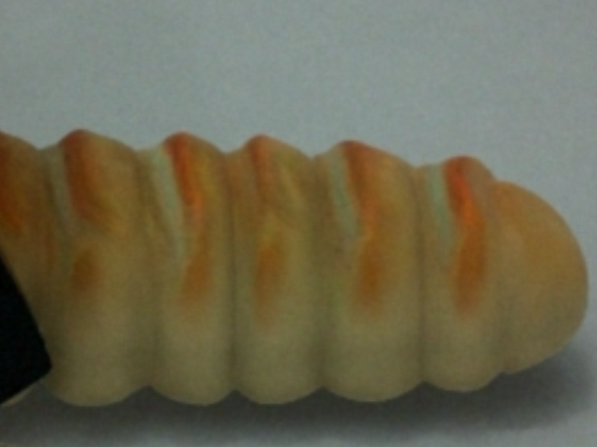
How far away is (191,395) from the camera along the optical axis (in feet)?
3.440

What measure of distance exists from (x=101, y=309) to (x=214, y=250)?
0.081 ft

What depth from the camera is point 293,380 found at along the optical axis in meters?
1.049

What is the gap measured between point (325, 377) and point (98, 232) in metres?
0.051

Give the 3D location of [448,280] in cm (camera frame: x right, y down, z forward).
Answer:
(2.8, 1.1, 105.4)

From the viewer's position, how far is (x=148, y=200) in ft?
3.464

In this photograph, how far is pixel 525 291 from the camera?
1056 millimetres

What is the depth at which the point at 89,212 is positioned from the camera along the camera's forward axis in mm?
1047

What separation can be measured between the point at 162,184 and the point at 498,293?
0.067 meters

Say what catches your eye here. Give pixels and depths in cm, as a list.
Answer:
- long bread (85, 212): 104.7 cm

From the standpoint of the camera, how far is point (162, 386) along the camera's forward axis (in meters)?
1.049

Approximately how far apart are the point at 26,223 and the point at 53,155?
2.5 cm

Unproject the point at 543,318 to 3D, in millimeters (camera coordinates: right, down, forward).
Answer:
(47, 18, 1058)

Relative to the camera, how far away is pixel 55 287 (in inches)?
41.05

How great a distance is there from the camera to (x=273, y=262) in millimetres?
1046
